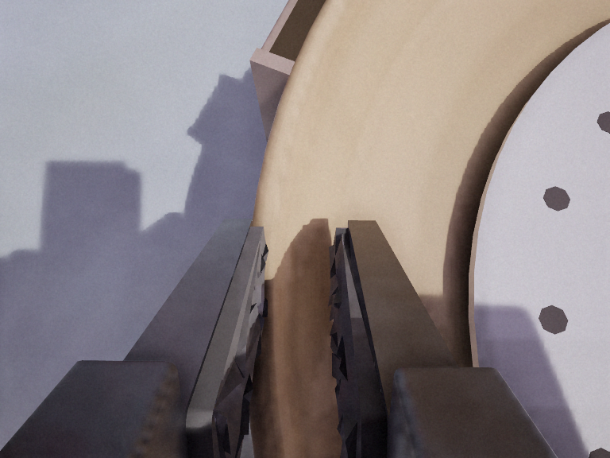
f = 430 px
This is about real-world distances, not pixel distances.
**How far is pixel (275, 421) away from pixel (133, 179)? Roughly is fine.**
12 cm

**which is deeper pixel (347, 26) or pixel (146, 58)**
pixel (146, 58)

**How far back from the lens is pixel (600, 109)? Roughly is fine.**
9 cm

**Give the range difference of pixel (167, 91) relative to pixel (275, 421). Roughly is fine.**
11 cm

